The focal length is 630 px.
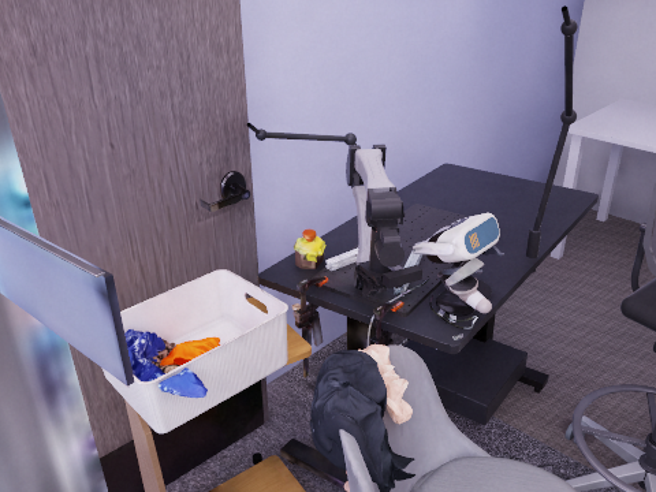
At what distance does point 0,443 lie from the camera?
1.831 ft

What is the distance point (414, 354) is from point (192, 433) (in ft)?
3.233

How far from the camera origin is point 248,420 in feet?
7.406

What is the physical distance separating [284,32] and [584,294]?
1999 mm

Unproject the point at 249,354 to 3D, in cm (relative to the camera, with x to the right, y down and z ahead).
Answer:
(-18.0, 25.0, 146.0)

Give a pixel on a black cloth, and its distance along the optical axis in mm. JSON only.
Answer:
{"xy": [362, 392], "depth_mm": 1226}

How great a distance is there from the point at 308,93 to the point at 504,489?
1400 mm

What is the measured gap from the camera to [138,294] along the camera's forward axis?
1765 mm

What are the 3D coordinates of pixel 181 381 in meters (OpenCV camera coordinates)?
(-0.300, 0.279, 1.307)

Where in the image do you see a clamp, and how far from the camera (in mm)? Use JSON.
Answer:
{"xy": [312, 316], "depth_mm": 1692}

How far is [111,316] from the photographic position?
1.117 feet

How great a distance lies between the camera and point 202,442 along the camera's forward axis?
7.007ft

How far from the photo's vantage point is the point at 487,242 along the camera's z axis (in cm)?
150.7

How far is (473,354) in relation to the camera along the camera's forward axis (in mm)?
2393

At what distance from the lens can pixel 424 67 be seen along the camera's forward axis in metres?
2.618

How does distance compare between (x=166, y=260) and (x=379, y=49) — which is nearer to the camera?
(x=166, y=260)

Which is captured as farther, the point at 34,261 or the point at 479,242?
the point at 479,242

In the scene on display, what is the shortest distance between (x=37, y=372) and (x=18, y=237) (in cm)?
21.3
